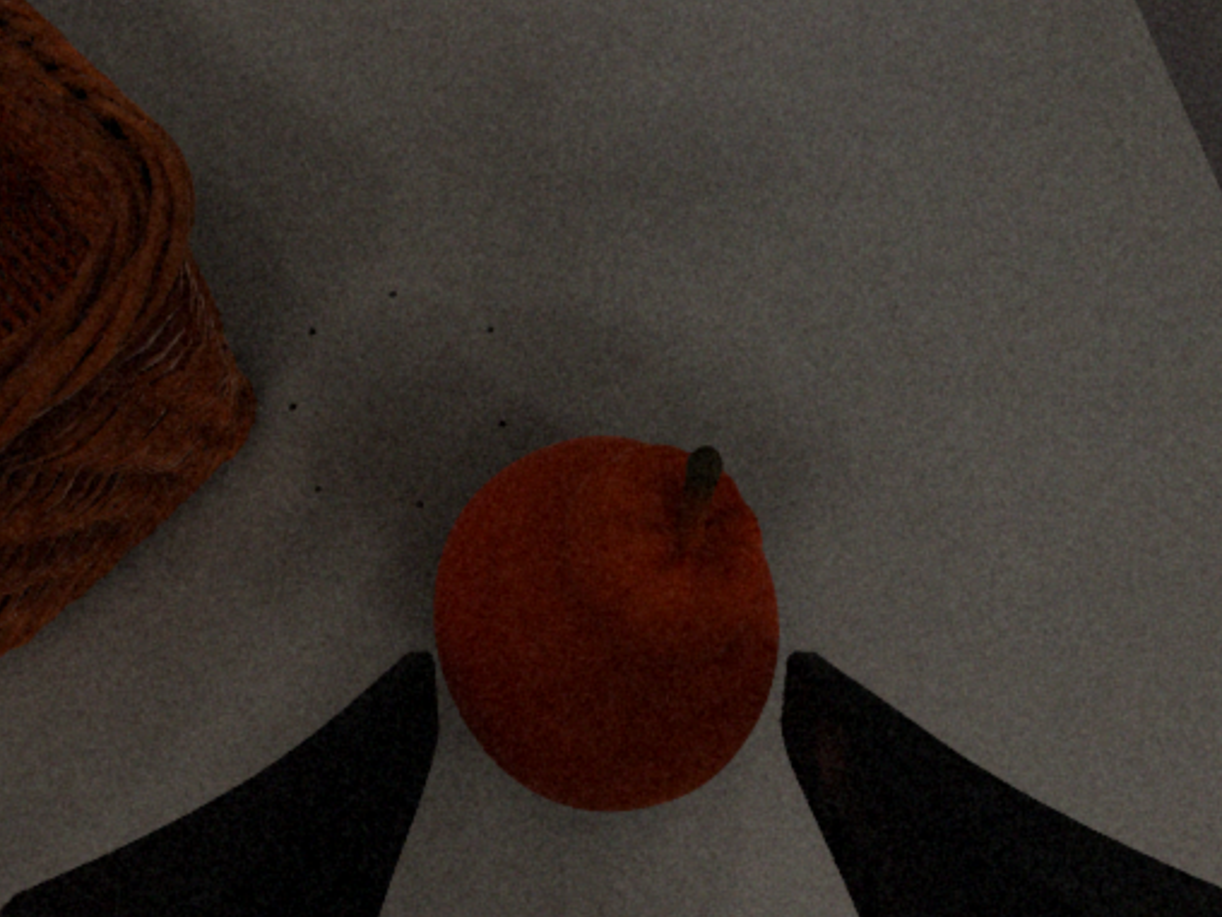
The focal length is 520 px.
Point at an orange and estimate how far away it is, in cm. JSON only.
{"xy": [629, 631], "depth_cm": 8.3}
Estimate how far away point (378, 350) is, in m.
0.20
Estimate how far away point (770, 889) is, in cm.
14.3
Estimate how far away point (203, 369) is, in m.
0.14
